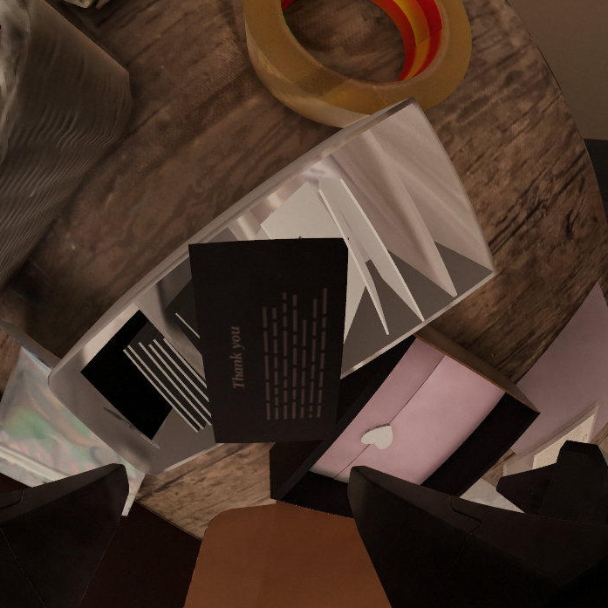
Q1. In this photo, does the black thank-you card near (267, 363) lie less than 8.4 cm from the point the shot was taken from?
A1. no

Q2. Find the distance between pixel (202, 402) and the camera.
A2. 15.2 cm

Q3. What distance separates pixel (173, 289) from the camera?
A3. 15.1 cm

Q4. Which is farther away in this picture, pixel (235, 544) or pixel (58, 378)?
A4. pixel (235, 544)

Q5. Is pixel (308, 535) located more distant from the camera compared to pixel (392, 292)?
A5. yes

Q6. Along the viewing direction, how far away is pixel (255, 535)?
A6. 19.6 cm

